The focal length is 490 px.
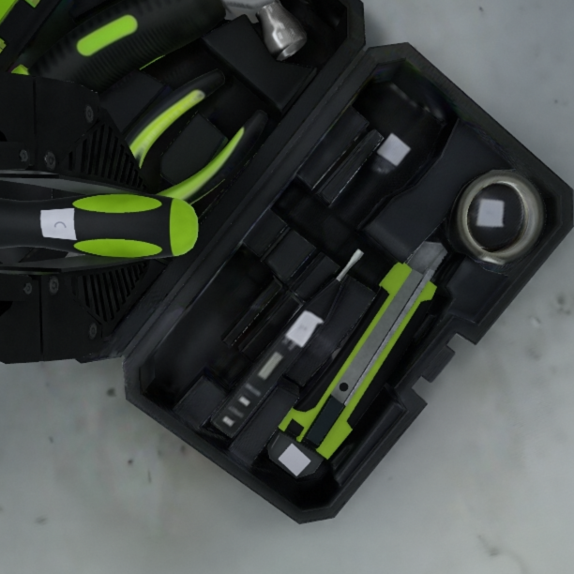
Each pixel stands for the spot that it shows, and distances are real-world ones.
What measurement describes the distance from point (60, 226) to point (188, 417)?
138 mm

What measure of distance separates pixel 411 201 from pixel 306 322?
91 mm

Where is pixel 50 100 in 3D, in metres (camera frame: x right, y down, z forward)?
(-0.064, -0.050, 0.132)

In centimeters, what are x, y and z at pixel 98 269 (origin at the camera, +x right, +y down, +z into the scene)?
(-6.3, -0.6, 16.2)

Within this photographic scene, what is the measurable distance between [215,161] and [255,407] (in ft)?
0.460

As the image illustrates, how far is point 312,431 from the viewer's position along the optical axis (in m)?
0.287

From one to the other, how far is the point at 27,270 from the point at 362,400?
0.205 meters

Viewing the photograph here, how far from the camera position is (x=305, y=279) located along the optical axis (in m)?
0.280

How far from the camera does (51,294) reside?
136 millimetres

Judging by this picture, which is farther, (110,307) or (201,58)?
(201,58)

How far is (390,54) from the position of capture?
0.852 feet

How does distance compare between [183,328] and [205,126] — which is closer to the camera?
[205,126]

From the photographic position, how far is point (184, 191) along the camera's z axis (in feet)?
0.871

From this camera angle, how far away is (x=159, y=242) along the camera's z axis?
0.623 feet

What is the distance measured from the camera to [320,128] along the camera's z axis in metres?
0.261

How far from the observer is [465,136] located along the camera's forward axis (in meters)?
0.276
